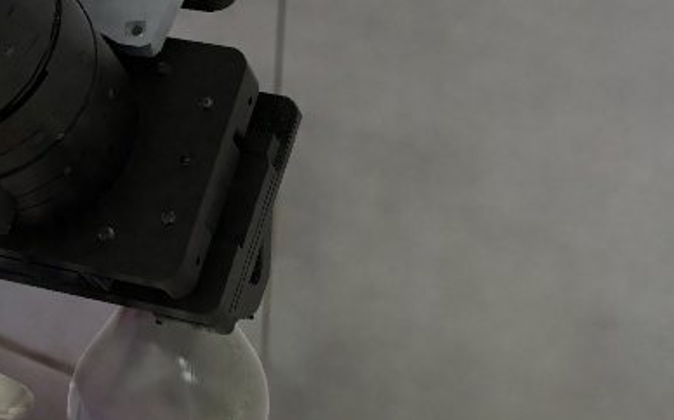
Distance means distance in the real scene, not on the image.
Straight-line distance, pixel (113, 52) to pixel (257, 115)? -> ~43 mm
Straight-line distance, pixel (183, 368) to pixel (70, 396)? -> ~43 mm
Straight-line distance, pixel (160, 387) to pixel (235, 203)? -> ~108 mm
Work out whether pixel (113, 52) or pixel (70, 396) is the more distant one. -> pixel (70, 396)
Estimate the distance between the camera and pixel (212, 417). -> ~557 mm
